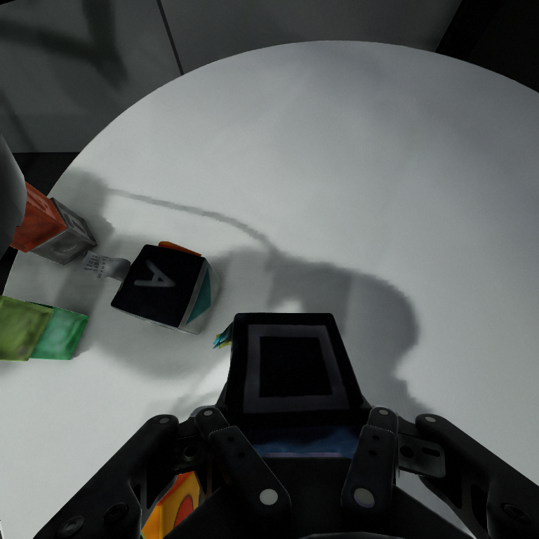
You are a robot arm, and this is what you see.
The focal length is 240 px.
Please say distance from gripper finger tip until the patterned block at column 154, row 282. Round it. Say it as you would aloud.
Sixteen centimetres
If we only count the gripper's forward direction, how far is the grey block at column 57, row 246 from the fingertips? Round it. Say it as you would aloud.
Fourteen centimetres
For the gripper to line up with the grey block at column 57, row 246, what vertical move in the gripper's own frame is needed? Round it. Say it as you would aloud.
Up: twelve centimetres
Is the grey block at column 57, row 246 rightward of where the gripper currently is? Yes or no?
No
